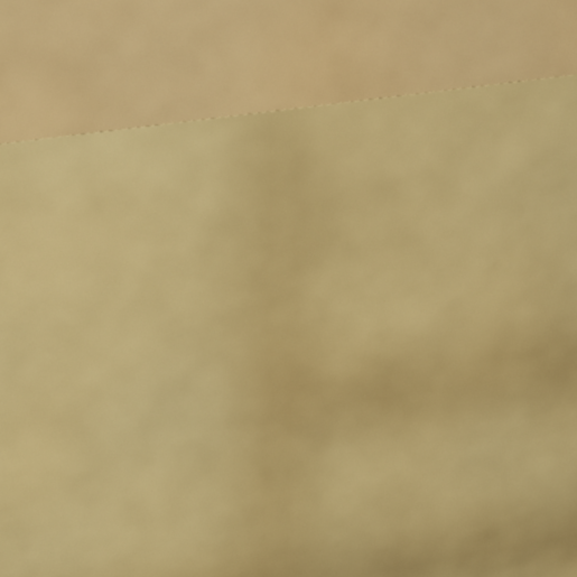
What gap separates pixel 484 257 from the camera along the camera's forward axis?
1561 mm

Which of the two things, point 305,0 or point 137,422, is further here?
point 137,422

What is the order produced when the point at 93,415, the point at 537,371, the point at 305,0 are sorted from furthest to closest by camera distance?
the point at 537,371 → the point at 93,415 → the point at 305,0

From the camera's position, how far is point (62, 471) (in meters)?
1.55

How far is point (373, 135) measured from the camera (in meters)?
1.48

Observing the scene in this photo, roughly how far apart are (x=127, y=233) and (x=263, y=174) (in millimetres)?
104

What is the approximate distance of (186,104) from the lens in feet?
4.66

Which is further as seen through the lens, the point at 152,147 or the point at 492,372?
the point at 492,372

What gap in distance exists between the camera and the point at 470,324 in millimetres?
1589

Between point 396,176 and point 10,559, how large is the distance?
0.41 metres

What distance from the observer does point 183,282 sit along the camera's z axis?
1.49 metres

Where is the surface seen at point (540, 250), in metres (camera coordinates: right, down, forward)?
(0.189, -0.028, 1.573)

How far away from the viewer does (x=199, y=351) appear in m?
1.53

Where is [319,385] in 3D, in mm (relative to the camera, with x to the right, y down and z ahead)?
(24, 73, 1577)

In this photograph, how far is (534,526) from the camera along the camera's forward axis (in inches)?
67.50

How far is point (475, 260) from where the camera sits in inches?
61.41

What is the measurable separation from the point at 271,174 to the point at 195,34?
126 mm

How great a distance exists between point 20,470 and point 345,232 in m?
0.29

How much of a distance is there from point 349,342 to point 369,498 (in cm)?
15.1

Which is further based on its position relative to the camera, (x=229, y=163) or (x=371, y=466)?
(x=371, y=466)

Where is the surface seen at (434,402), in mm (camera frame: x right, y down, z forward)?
(112, 88, 1618)

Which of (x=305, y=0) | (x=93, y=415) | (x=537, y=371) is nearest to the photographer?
(x=305, y=0)

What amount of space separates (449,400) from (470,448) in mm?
53
